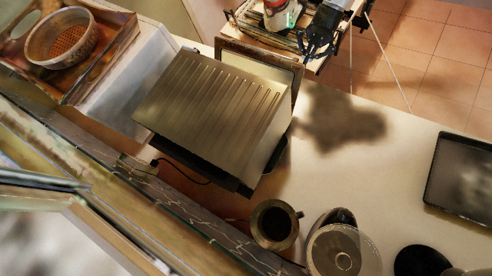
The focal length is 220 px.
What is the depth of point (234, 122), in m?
0.617
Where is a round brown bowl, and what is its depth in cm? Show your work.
Pixel: (68, 44)
Endpoints: (28, 59), (94, 19)
Span in pixels = √((94 − 28)² + (59 − 19)²) = 77 px
Actual span ≈ 25.2 cm
Depth = focal length × actual span / span in pixels = 220 × 25.2 / 77 = 72.0 cm
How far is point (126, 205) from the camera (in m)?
0.512
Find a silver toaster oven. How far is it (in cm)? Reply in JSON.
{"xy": [234, 99], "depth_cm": 64.4}
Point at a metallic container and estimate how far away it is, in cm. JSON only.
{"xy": [278, 235], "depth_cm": 72.2}
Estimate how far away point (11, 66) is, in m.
0.756
